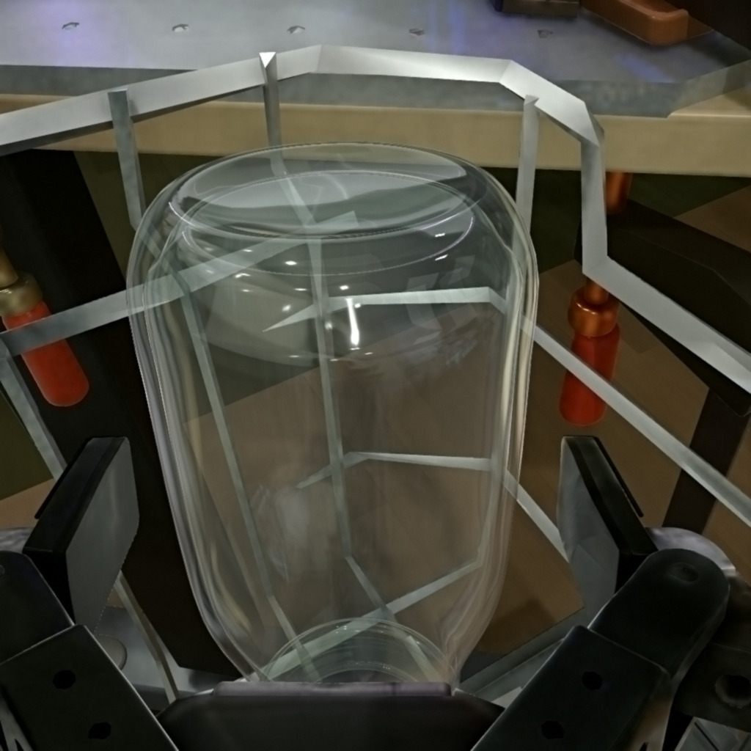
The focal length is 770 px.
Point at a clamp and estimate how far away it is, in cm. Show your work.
Location: (62, 365)
Edge pixels: (37, 384), (78, 362)
Size in the image = sqrt((78 - 37)**2 + (384 - 362)**2) = 47 px
Real size ~ 2.2 cm
Depth = focal length * real size / size in the image = 770 * 2.2 / 47 = 36.0 cm
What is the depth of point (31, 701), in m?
0.086
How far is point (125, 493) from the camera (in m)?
0.151
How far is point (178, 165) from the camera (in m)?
1.585
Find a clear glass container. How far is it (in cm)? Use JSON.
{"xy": [387, 266], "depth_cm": 11.2}
